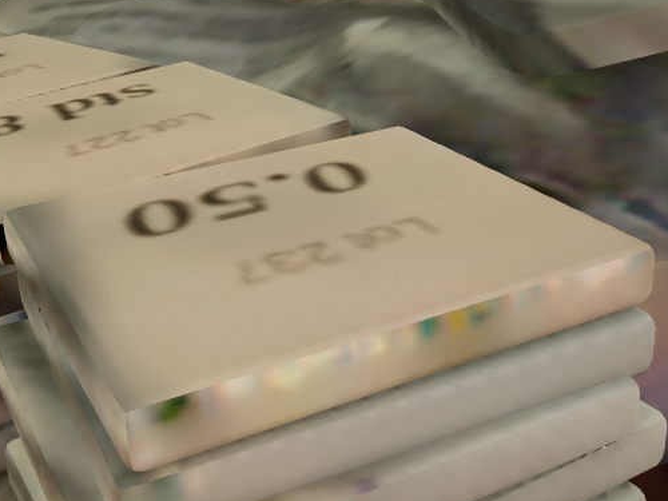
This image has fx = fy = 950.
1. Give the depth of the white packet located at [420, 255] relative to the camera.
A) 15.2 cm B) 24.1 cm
A
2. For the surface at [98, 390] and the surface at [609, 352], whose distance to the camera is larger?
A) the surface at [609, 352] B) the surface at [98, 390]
A
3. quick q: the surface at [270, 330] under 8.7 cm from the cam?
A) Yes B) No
B
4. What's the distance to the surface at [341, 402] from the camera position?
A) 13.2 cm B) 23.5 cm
A
